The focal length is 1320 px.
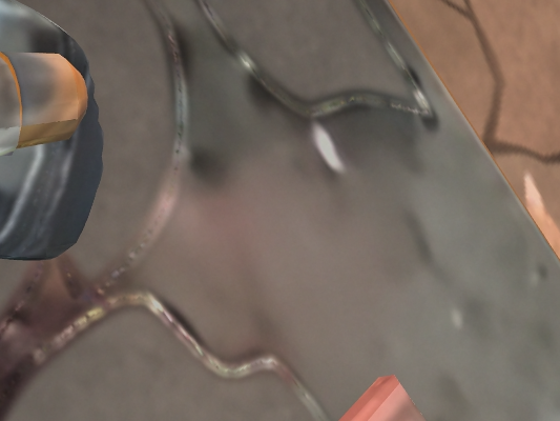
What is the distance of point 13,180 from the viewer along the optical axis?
0.356 meters

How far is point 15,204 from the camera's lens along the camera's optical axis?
1.168 feet

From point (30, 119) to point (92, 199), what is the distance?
0.122 ft

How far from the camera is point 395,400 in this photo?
411 millimetres

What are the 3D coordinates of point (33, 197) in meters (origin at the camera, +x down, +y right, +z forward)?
(-0.004, -0.067, 0.358)

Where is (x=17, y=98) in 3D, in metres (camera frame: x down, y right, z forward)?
(-0.029, -0.068, 0.340)

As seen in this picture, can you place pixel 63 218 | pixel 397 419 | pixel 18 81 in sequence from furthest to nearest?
pixel 397 419
pixel 63 218
pixel 18 81

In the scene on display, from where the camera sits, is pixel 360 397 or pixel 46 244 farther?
pixel 360 397

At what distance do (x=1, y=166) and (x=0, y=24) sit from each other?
4.0 cm

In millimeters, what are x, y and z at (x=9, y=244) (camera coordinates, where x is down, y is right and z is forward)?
(9, -73, 356)

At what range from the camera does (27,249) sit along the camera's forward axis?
360 millimetres

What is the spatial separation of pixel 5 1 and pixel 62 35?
18mm

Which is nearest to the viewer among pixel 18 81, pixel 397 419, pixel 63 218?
pixel 18 81

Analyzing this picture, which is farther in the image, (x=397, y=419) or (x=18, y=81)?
(x=397, y=419)

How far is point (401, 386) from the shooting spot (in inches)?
16.28

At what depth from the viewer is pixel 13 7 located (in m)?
0.369

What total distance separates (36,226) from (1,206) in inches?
0.44

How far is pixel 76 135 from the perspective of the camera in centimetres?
37.0

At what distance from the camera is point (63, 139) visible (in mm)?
356

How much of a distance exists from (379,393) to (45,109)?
0.141 meters

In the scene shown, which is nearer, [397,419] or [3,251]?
[3,251]

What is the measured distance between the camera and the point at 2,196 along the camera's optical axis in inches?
13.95
